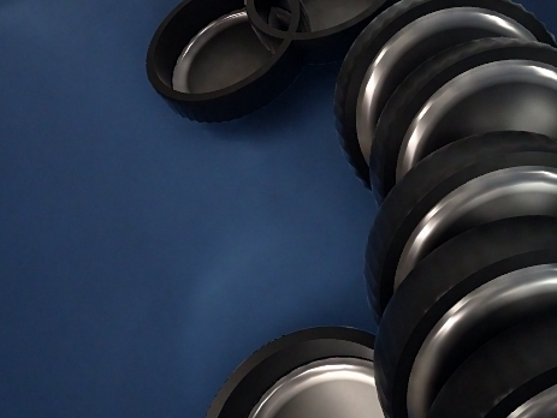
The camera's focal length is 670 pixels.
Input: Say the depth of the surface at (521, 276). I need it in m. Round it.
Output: 0.11 meters
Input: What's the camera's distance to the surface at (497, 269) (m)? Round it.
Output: 0.11 meters
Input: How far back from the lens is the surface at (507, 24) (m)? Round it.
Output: 0.15 meters
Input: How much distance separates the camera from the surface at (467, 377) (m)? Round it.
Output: 0.11 meters
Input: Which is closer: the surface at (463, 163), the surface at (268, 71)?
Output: the surface at (463, 163)
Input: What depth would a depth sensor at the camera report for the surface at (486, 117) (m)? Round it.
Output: 0.14 meters
